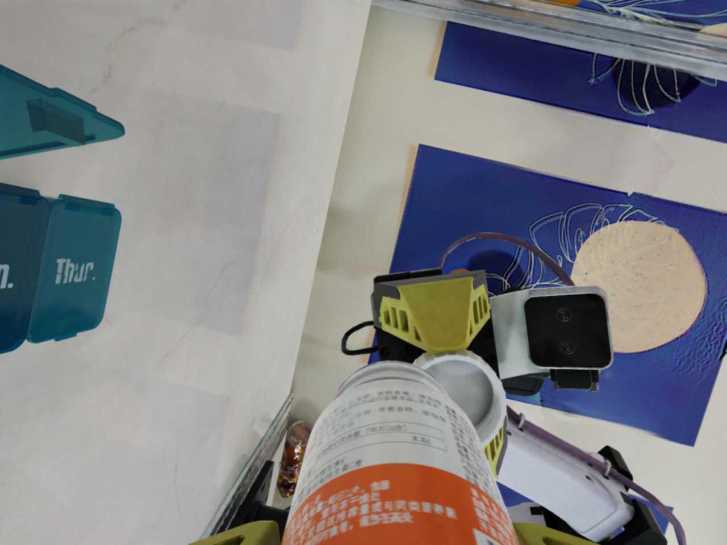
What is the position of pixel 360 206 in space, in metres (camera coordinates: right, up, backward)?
(-0.005, 0.119, -0.760)

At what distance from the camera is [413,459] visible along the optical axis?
0.236 ft

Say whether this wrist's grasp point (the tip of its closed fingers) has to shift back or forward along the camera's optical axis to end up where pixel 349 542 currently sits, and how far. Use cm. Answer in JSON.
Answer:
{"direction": "back", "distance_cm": 2.8}

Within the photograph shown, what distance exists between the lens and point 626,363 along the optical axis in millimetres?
758

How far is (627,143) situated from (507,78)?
0.767ft

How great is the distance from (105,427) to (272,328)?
0.296 m

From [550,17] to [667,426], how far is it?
29.17 inches

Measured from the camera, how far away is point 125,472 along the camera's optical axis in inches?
8.92

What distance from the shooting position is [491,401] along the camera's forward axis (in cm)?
18.1

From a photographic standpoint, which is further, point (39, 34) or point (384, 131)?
point (384, 131)

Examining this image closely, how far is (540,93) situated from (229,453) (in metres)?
0.724

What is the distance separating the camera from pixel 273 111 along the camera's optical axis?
329mm

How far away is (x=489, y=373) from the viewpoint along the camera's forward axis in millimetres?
167

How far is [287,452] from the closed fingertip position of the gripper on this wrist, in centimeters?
74.3

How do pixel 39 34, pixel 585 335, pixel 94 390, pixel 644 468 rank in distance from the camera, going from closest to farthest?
pixel 39 34, pixel 94 390, pixel 585 335, pixel 644 468

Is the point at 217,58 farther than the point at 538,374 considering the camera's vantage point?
No

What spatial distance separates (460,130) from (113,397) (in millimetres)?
683

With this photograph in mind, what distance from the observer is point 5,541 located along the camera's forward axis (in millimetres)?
151

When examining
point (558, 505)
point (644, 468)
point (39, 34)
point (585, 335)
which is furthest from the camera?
point (644, 468)

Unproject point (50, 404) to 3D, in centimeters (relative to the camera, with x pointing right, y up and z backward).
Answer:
(-11.8, -5.0, -15.8)

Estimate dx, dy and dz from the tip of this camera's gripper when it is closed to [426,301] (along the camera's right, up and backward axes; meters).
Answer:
(0.021, 0.041, -0.100)

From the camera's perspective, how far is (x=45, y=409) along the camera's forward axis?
15.6 centimetres

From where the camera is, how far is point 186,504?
1.095 ft

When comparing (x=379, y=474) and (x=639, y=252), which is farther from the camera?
(x=639, y=252)

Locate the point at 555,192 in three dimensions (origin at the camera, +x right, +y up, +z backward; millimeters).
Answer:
(337, 140, -736)

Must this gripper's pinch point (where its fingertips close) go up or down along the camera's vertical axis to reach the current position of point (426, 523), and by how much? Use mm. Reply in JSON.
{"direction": "up", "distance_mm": 18}

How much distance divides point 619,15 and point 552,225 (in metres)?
0.342
